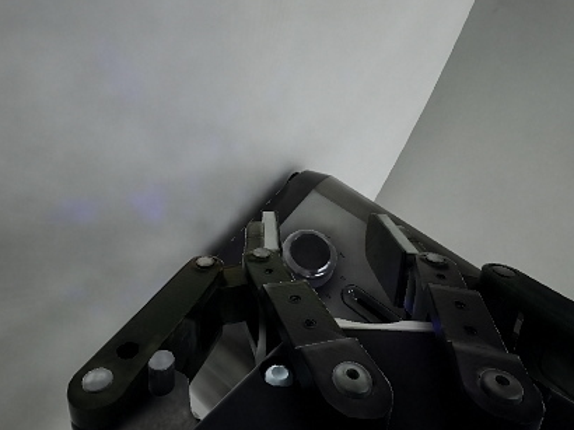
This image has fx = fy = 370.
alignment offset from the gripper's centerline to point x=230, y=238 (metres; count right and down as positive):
(-0.044, 0.028)
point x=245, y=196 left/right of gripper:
left
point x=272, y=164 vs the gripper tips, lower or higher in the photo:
higher
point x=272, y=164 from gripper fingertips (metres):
0.059
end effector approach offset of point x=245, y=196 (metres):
0.041
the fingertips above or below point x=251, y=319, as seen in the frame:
above
